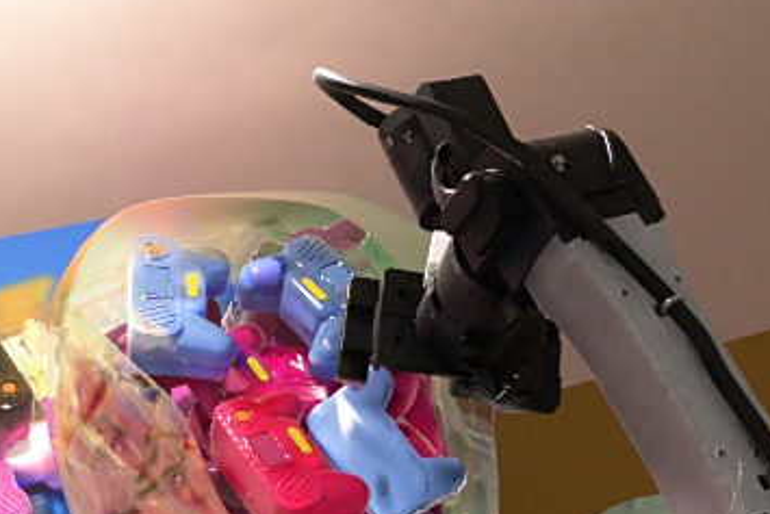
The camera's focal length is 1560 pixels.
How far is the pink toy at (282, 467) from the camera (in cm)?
109.7
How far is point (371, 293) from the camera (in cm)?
94.6
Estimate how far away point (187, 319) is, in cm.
111.6
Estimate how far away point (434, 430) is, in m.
1.207
